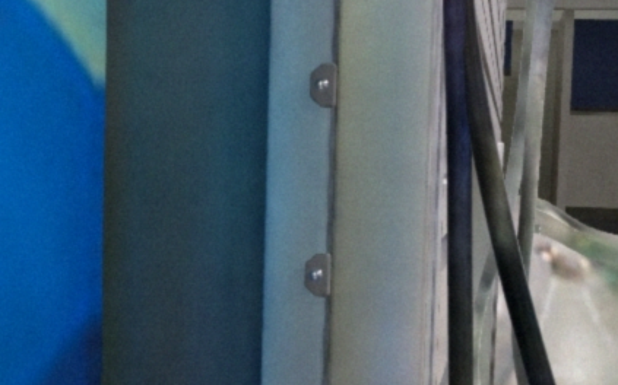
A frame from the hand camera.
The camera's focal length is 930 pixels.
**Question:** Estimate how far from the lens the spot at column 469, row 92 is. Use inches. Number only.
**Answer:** 7.8

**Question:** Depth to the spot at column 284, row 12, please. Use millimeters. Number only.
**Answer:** 195

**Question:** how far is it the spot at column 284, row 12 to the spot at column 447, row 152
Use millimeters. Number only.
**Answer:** 46

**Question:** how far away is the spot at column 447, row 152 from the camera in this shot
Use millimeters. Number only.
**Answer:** 200

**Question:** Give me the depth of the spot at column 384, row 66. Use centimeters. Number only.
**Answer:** 19.2

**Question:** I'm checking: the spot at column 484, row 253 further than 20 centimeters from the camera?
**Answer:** yes

